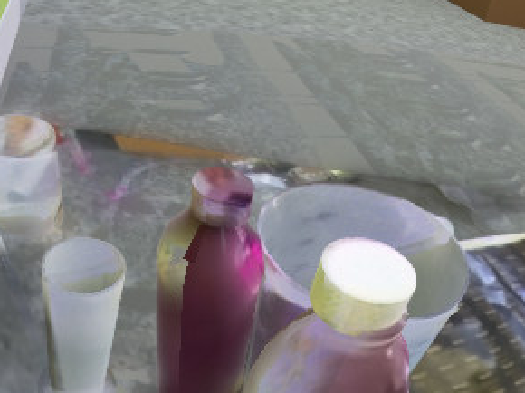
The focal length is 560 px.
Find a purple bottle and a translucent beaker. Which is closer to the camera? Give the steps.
Purple bottle: at (198, 290), depth ≈ 25.9 cm
Translucent beaker: at (2, 153), depth ≈ 48.5 cm
Comparison: 25.9 < 48.5
Closer: purple bottle
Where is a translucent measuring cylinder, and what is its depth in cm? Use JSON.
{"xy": [82, 346], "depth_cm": 29.7}
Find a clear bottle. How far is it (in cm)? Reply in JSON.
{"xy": [328, 390], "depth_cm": 15.9}
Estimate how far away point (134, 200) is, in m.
0.548
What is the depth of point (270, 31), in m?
1.117
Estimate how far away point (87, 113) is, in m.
0.692
